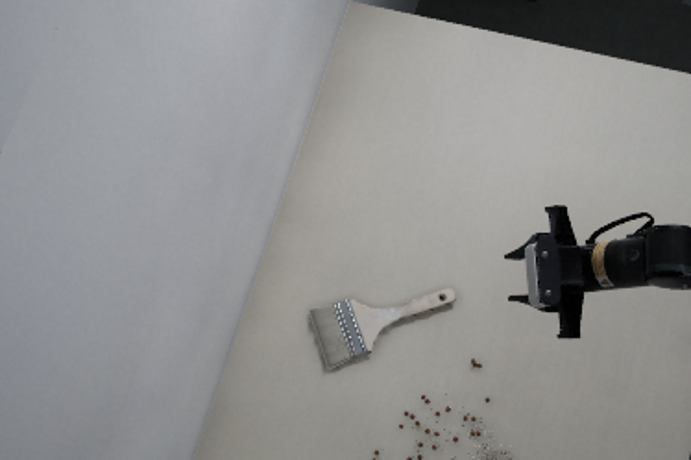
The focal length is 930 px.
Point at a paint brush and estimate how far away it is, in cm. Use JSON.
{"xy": [340, 326], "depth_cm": 150.5}
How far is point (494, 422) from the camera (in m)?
1.42
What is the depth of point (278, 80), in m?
1.41
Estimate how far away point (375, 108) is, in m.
1.65
